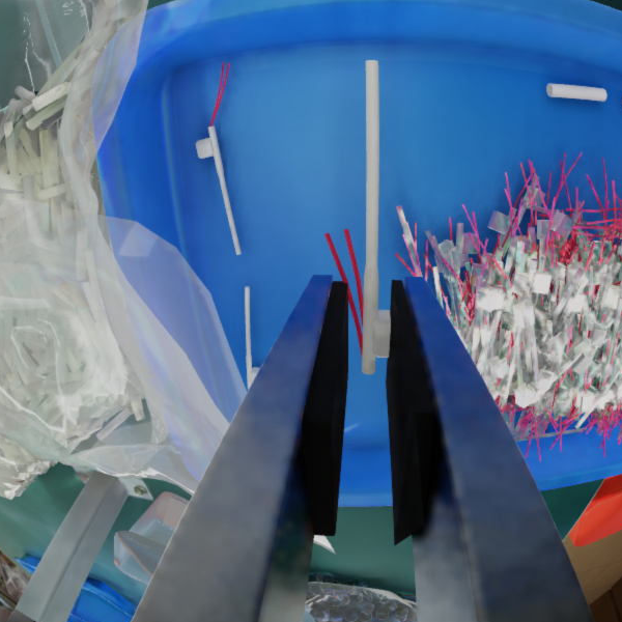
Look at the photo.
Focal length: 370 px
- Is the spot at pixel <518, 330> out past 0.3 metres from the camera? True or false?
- false
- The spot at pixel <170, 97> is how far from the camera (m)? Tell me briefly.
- Close to 0.146 metres.
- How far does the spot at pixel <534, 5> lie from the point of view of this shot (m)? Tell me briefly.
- Roughly 0.083 metres.
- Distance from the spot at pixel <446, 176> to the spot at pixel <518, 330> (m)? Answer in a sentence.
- They're about 0.074 metres apart.
